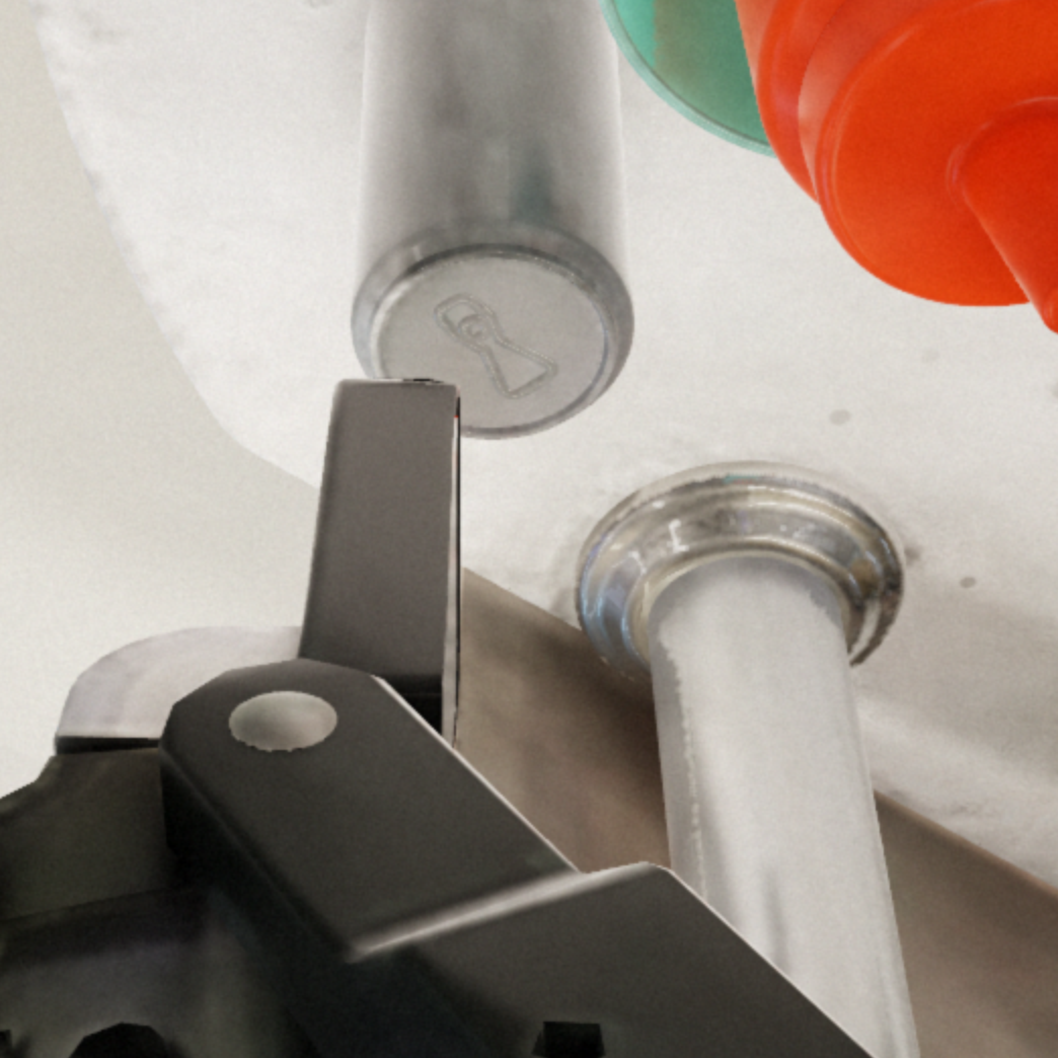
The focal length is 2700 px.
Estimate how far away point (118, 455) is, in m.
1.103
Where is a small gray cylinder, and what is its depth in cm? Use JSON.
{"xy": [517, 140], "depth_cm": 25.9}
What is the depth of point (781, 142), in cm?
20.4
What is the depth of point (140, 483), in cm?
111.4
